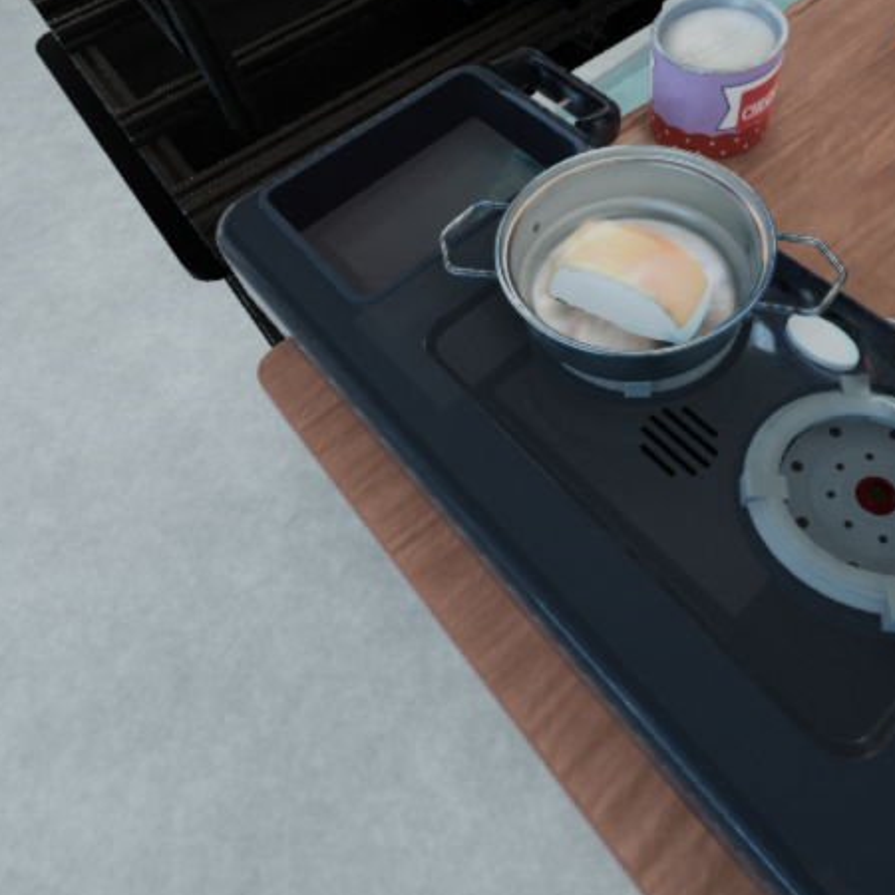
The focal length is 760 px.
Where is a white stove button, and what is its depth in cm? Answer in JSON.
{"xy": [826, 347], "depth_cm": 28.3}
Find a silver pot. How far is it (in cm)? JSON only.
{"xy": [722, 239], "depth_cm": 30.2}
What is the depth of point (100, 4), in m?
0.592
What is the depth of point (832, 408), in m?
0.264
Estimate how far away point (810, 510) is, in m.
0.251
